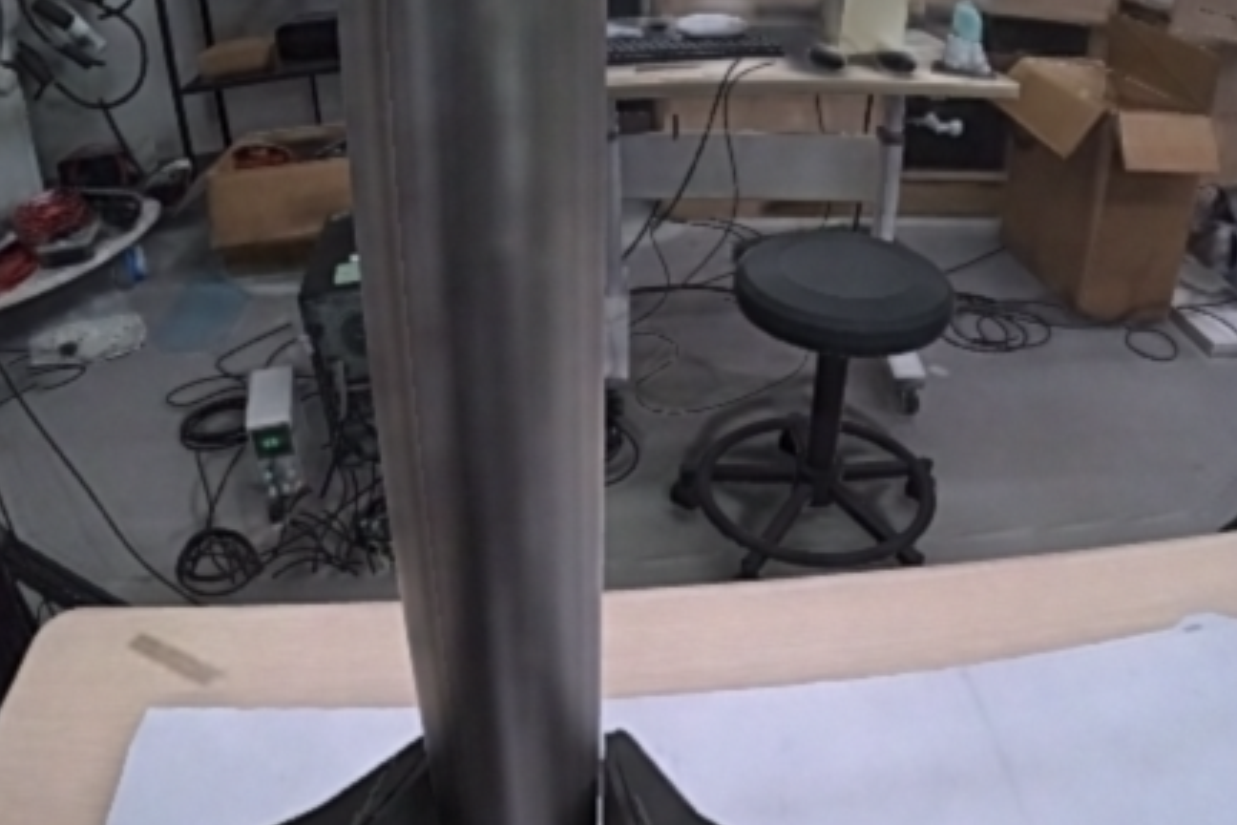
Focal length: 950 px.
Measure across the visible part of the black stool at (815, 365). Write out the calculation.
Physical size ≈ 47.5 cm
Endpoints: (796, 567), (829, 232)
Size in pixels = √((829 - 796)² + (567 - 232)²) = 337 px
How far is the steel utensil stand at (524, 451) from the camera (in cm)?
7.7
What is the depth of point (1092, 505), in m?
1.48
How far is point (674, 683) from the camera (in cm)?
44.0
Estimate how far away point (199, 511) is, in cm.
158.2
